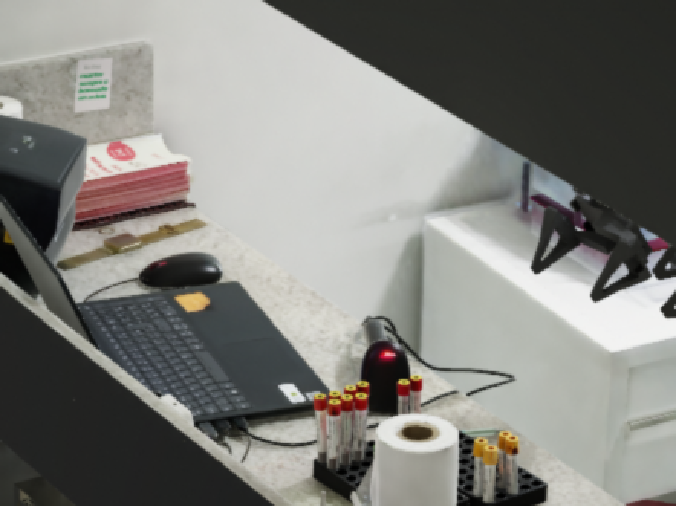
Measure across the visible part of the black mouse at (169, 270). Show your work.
Real span ≈ 10.7 cm
Endpoints: (139, 273), (221, 267)
Apparent span = √((221 - 139)² + (273 - 267)²) = 82 px
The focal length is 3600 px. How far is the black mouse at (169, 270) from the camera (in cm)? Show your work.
Depth = focal length × real span / apparent span = 3600 × 10.7 / 82 = 469.8 cm
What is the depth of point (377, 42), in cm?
336.1
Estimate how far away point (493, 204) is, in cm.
533.0
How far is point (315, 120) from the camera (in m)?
5.106
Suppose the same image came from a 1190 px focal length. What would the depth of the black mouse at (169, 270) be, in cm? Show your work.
Depth = focal length × real span / apparent span = 1190 × 10.7 / 82 = 155.3 cm
